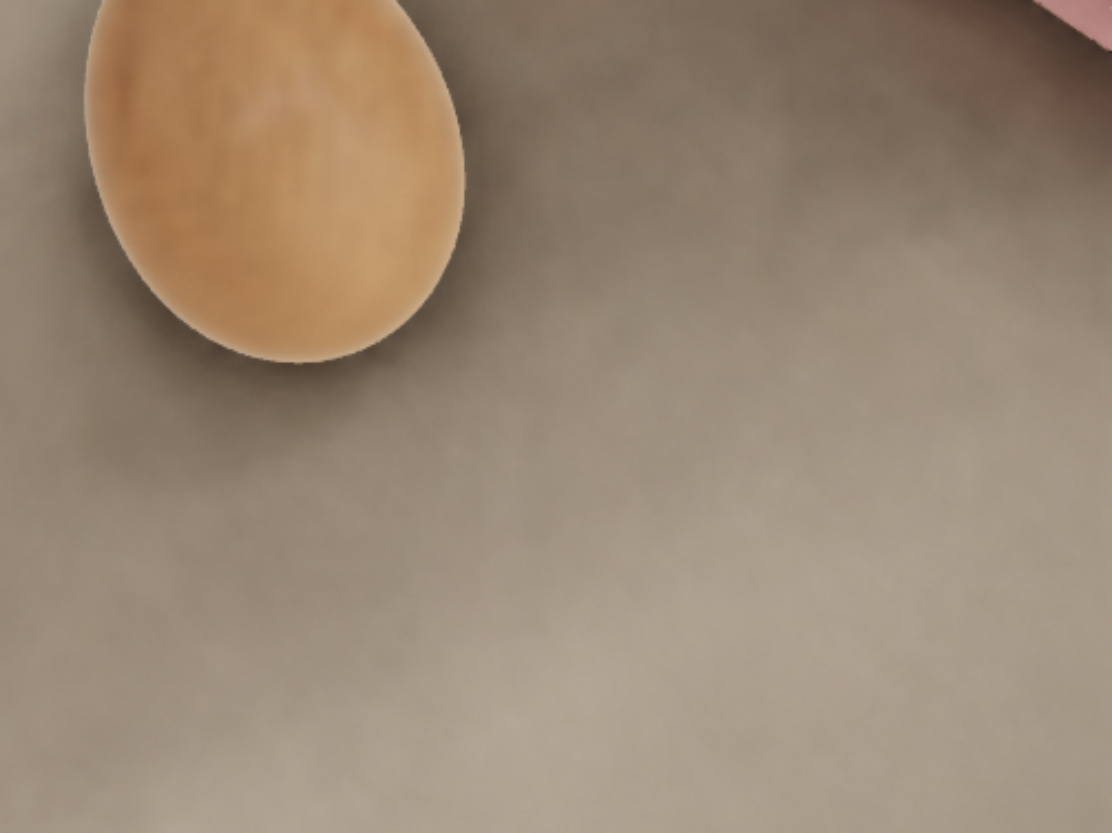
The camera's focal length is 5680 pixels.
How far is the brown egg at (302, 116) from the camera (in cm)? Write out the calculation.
Real span ≈ 3.9 cm
Endpoints: (108, 214), (430, 53)
Span in the image = √((430 - 108)² + (214 - 53)²) = 360 px
Distance = focal length · real span / span in the image = 5680 · 3.9 / 360 = 61.5 cm
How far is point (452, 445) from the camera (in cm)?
63.3
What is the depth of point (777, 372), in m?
0.634
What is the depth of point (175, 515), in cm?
63.1
